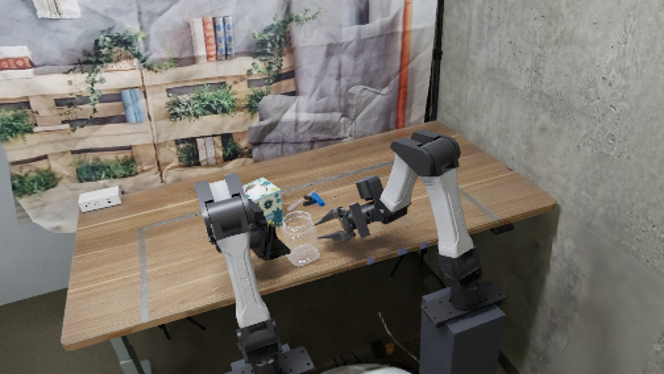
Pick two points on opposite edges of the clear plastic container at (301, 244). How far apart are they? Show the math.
Real span: about 14.7 cm
Opposite edges: (294, 212), (306, 263)
Apparent span = sqrt((306 - 294)^2 + (263 - 212)^2) = 52 px
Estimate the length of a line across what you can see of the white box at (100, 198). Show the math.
Real span: about 14.6 cm
Opposite edges: (79, 204), (121, 194)
Apparent span = sqrt((121 - 79)^2 + (204 - 194)^2) = 43 px
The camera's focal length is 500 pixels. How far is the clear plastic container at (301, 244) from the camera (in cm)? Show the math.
Depth = focal length * real span / apparent span = 500 * 14.7 / 52 = 141.3 cm
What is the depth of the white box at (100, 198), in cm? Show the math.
Depth = focal length * real span / apparent span = 500 * 14.6 / 43 = 169.8 cm
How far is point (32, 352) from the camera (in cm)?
242.7
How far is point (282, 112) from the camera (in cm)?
189.8
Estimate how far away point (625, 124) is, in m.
1.227
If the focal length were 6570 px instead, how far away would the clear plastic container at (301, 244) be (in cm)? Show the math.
Depth = focal length * real span / apparent span = 6570 * 14.7 / 52 = 1857.3 cm
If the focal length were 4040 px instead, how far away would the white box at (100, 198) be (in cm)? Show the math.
Depth = focal length * real span / apparent span = 4040 * 14.6 / 43 = 1371.7 cm
